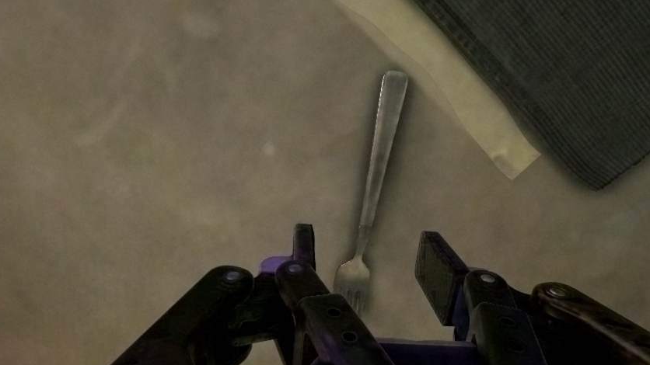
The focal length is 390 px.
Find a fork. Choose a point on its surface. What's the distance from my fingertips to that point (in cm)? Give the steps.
Where the fingertips would meet: at (363, 245), depth ~ 17.0 cm
Fork: at (350, 273), depth ~ 29.0 cm
Forward = object depth - fingertip depth = 29.0 - 17.0 = 12.0 cm
Right of the fingertips ~ 0.9 cm
Down from the fingertips ~ 3.4 cm
Distance = sqrt(forward**2 + right**2 + down**2) = sqrt(12.0**2 + 0.9**2 + 3.4**2) = 12.5 cm
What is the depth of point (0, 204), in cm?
27.4
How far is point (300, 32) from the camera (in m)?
0.239
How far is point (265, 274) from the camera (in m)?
0.127
